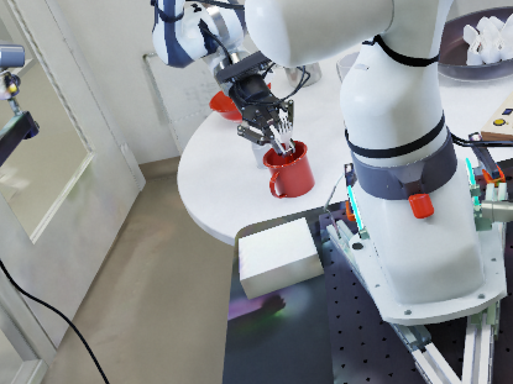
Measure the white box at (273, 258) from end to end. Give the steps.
True span ≈ 10.9 cm
Endpoints: (239, 270), (315, 245)
Span in pixels = √((315 - 239)² + (270 - 245)²) = 80 px
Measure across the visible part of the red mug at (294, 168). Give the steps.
True span ≈ 7.9 cm
Endpoints: (270, 175), (310, 165)
Span in pixels = √((310 - 270)² + (175 - 165)²) = 41 px
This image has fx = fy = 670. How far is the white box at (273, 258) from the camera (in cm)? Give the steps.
Depth = focal length · true span / span in pixels = 670 · 10.9 / 80 = 91.3 cm
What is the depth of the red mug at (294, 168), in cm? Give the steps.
Depth = focal length · true span / span in pixels = 670 · 7.9 / 41 = 129.1 cm
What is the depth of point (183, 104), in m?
2.865
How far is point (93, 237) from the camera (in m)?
2.630
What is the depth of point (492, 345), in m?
0.710
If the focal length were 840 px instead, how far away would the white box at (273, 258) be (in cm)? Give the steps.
Depth = focal length · true span / span in pixels = 840 · 10.9 / 80 = 114.5 cm
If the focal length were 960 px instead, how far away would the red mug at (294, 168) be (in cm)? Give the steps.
Depth = focal length · true span / span in pixels = 960 · 7.9 / 41 = 185.0 cm
